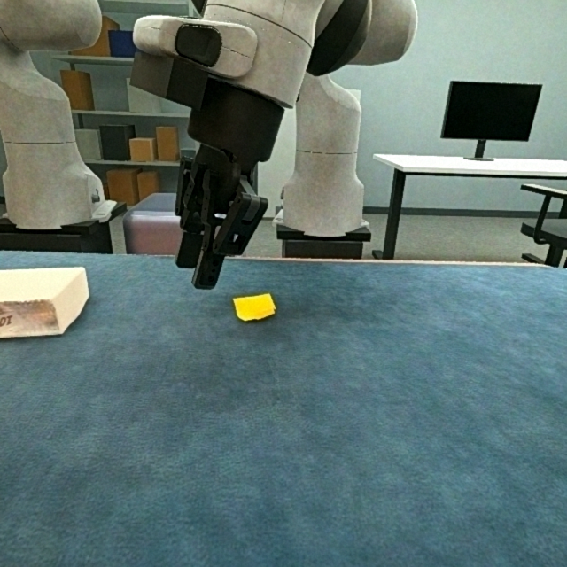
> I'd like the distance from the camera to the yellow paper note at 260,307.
18.3 in, roughly.
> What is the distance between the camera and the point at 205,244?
Around 13.8 in.
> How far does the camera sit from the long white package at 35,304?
About 14.9 in.
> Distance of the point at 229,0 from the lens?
The camera is 11.1 in from the point at 229,0.
